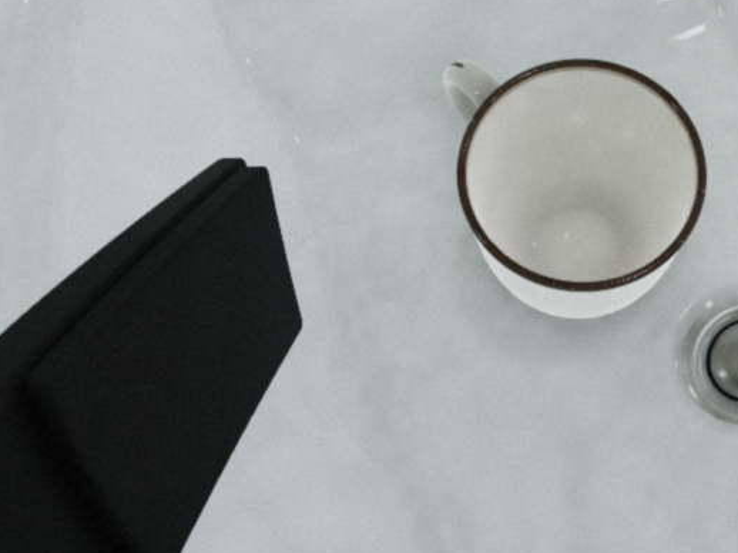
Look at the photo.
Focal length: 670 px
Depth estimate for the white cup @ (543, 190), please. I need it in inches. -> Roughly 10.8 in
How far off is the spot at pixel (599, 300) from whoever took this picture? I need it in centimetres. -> Roughly 19.8 cm
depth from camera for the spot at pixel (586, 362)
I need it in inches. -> Roughly 10.6 in
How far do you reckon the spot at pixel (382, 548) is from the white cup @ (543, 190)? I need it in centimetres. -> Roughly 16.3 cm
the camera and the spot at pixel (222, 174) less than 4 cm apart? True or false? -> False
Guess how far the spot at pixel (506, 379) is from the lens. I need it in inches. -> Roughly 10.9 in
